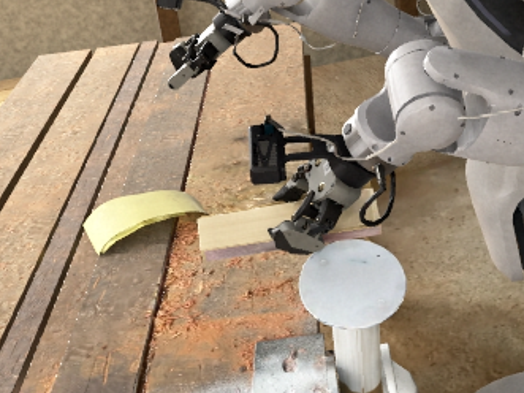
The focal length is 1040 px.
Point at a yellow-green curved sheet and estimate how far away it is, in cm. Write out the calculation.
Position in the image: (132, 217)
Edge pixels: (87, 233), (191, 195)
Span in pixels = sqrt((191 - 87)**2 + (233 - 195)**2) = 111 px
Physical span ~ 19.6 cm
Depth = focal length * physical span / span in pixels = 1040 * 19.6 / 111 = 183.6 cm
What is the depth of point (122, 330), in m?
1.520
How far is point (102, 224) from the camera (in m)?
1.813
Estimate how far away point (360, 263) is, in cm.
126.4
